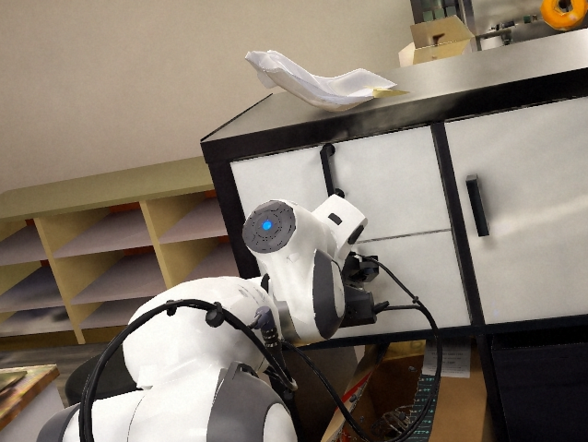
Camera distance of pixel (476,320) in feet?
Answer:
4.2 ft
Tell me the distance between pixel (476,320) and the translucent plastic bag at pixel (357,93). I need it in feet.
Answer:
1.3 ft
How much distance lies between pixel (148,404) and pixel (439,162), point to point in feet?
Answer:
2.4 ft
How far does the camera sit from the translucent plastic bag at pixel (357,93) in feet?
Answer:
4.2 ft
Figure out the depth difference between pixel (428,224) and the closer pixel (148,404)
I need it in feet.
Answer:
2.1 ft
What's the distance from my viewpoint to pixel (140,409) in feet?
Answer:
2.0 ft
